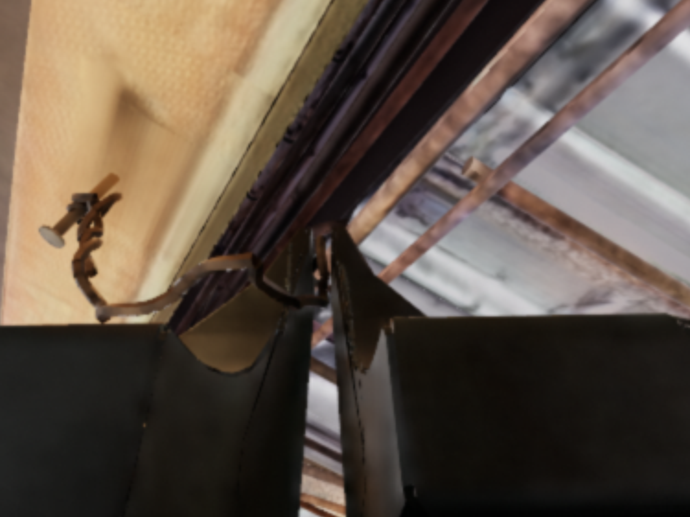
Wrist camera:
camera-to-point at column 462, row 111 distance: 20.7cm
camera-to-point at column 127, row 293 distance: 18.2cm
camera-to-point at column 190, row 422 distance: 4.4cm
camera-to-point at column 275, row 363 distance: 8.5cm
